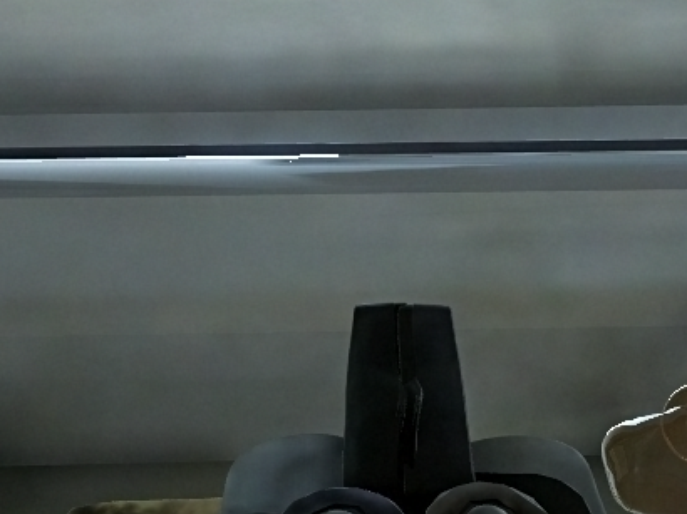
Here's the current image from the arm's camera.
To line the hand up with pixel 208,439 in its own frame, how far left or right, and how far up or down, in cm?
left by 4.9 and down by 10.3

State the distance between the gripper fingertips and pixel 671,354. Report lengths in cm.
16.3

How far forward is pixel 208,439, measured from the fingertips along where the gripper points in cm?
12.1

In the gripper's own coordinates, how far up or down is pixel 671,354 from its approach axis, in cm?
down by 7.6

